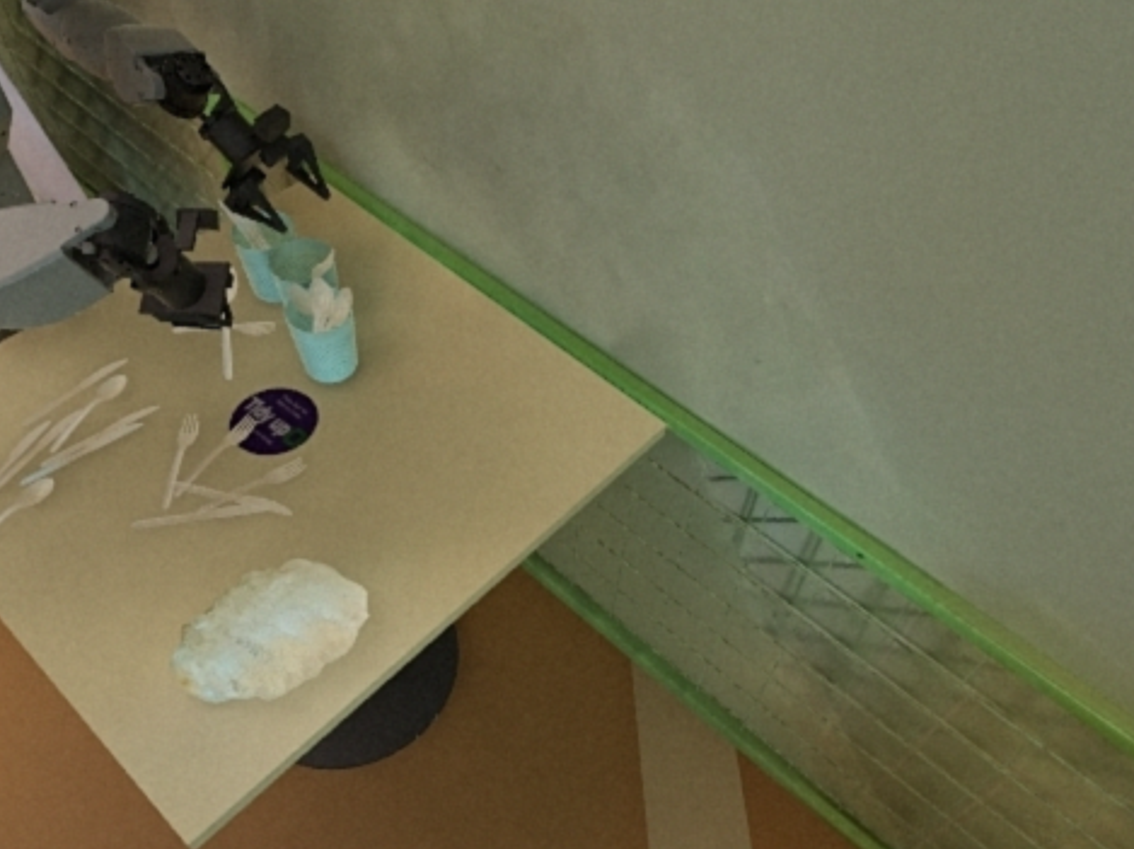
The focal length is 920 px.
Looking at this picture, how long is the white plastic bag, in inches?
approximately 8.2 inches
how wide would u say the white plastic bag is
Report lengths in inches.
approximately 5.5 inches
